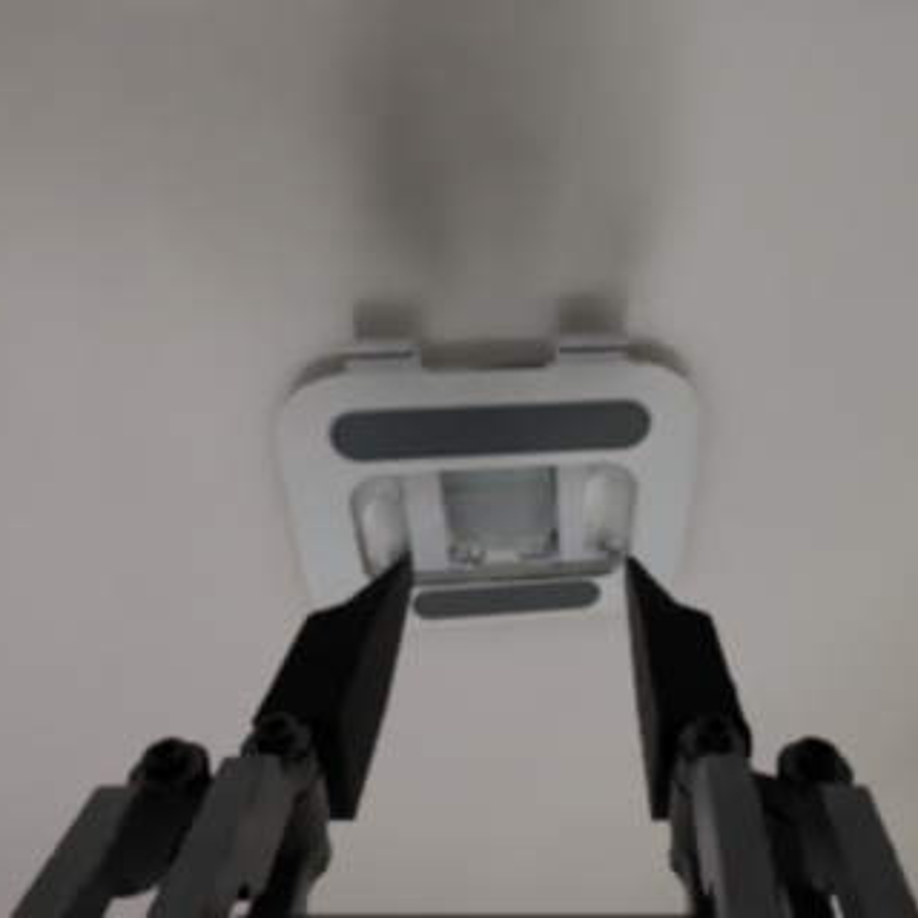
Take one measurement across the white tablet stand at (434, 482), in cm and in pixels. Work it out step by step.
Real span ≈ 15.2 cm
Edge pixels: (287, 486), (694, 475)
Span in pixels = √((694 − 287)² + (486 − 475)²) = 407 px
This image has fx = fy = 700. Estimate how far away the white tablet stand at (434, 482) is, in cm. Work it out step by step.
Depth = focal length × real span ÷ span in pixels = 700 × 15.2 ÷ 407 = 26.1 cm
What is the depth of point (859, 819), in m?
0.08
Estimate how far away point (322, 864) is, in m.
0.10
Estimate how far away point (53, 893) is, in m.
0.07
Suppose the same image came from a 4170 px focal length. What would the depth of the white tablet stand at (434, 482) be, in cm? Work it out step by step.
Depth = focal length × real span ÷ span in pixels = 4170 × 15.2 ÷ 407 = 155.7 cm
